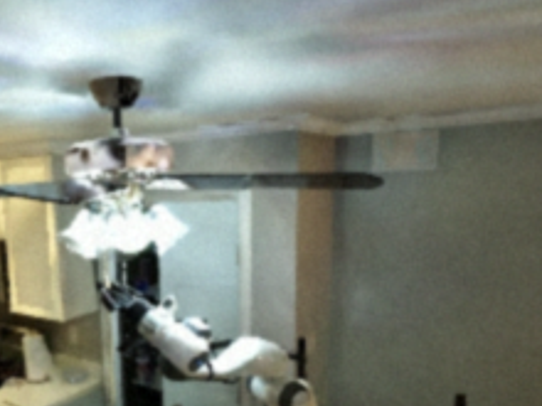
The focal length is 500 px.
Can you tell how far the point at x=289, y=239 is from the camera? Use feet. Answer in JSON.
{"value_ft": 8.0}

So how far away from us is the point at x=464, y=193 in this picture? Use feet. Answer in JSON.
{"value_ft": 8.6}

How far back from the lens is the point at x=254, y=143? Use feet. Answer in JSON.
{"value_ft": 8.2}

